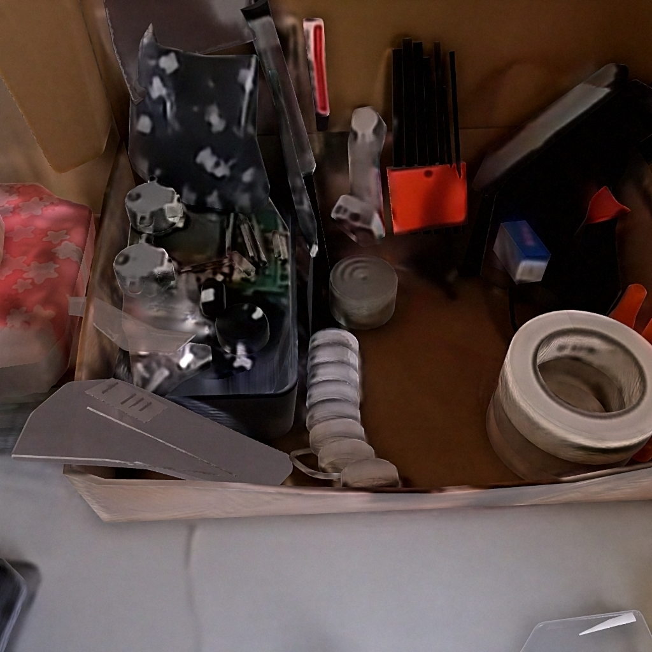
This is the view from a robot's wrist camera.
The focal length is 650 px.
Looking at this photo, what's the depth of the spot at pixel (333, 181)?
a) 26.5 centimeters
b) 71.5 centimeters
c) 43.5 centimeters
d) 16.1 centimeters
c) 43.5 centimeters
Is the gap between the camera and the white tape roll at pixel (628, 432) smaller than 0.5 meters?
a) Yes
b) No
a) Yes
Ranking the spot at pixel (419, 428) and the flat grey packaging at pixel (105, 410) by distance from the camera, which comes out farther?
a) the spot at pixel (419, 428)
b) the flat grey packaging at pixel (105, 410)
a) the spot at pixel (419, 428)
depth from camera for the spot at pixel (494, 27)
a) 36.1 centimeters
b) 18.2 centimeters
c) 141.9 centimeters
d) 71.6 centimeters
a) 36.1 centimeters
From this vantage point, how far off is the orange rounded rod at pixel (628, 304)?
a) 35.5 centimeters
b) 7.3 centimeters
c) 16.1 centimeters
a) 35.5 centimeters
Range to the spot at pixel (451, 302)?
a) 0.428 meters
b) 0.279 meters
a) 0.428 meters
